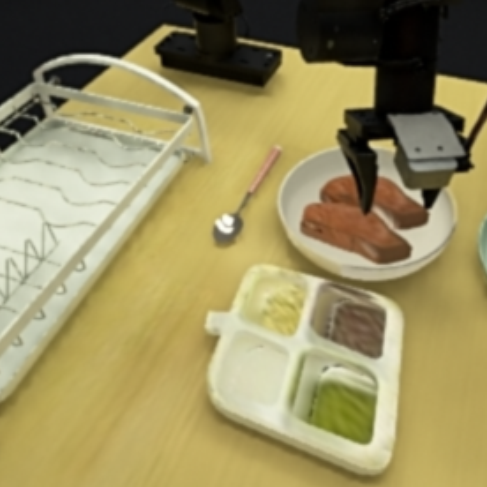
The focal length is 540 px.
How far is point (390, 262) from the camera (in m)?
0.593
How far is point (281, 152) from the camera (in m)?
0.739
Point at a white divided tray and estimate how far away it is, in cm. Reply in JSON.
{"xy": [292, 323], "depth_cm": 52.5}
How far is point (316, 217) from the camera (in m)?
0.617
